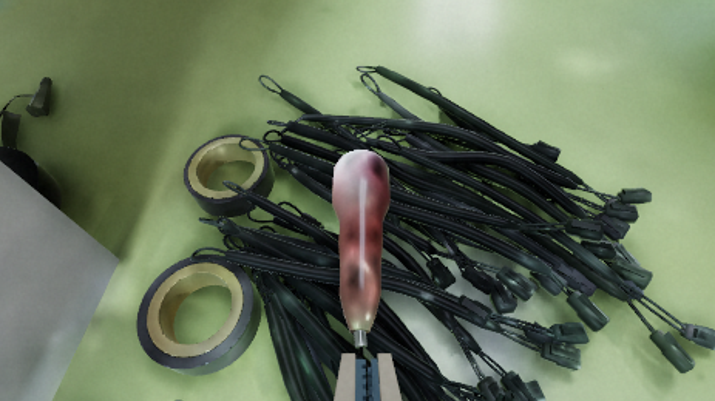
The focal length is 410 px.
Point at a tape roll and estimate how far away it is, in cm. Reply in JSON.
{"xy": [232, 333], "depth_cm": 18.4}
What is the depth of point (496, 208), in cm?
22.1
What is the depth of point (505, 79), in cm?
29.3
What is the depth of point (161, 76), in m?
0.308
